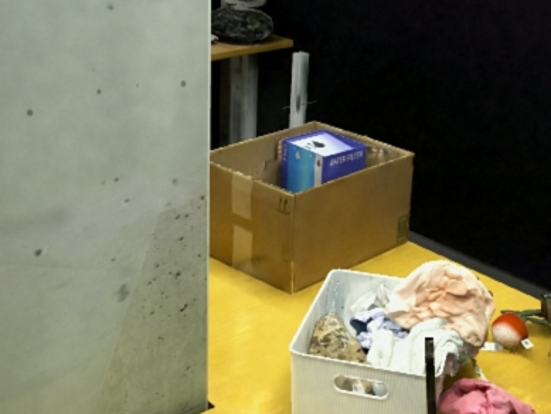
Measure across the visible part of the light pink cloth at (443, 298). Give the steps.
Actual size: about 20.2 cm
Edges: (395, 287), (494, 311)
Size in the image = sqrt((494 - 395)^2 + (311 - 287)^2) = 102 px
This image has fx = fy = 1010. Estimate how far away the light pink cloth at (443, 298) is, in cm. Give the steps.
Distance from the camera = focal length * actual size / size in the image = 1010 * 20.2 / 102 = 200.0 cm
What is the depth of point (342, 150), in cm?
277.4
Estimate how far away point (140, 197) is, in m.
1.729
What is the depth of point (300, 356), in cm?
189.9
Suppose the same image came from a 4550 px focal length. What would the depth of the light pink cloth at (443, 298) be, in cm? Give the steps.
Distance from the camera = focal length * actual size / size in the image = 4550 * 20.2 / 102 = 901.1 cm
